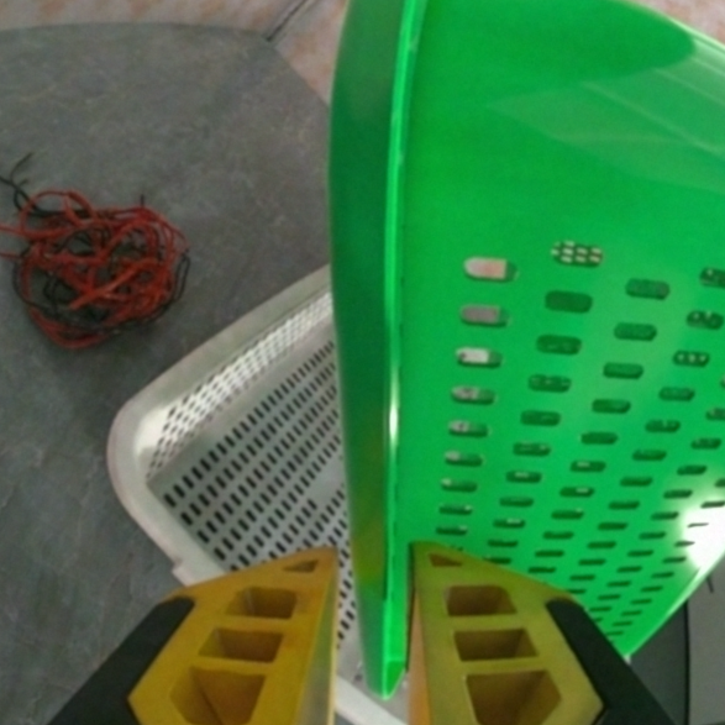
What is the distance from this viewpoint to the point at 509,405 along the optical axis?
0.075 meters

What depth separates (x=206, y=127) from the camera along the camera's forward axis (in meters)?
0.469

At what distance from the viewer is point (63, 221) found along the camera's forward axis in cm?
25.8

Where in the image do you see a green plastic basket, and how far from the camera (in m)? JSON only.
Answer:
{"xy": [471, 135], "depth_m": 0.054}

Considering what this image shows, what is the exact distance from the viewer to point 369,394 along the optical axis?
0.059 m

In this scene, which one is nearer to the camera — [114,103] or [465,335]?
[465,335]

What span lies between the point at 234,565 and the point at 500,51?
310 millimetres

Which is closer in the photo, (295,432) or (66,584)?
(66,584)

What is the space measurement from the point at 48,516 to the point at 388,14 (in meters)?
0.278

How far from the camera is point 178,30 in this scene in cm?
51.8

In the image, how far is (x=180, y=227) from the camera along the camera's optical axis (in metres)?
0.382

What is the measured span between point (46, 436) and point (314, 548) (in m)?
0.232

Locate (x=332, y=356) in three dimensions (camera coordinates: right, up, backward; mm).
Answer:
(-28, 6, -444)

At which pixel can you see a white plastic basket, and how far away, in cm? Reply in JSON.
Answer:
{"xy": [125, 465], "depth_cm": 16.6}

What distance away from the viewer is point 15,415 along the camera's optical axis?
22.2 cm

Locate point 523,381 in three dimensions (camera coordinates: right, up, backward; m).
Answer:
(0.026, -0.003, -0.072)

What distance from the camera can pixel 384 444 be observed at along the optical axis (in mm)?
62

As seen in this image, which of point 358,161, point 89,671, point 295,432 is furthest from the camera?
point 295,432

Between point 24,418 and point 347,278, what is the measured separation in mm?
268
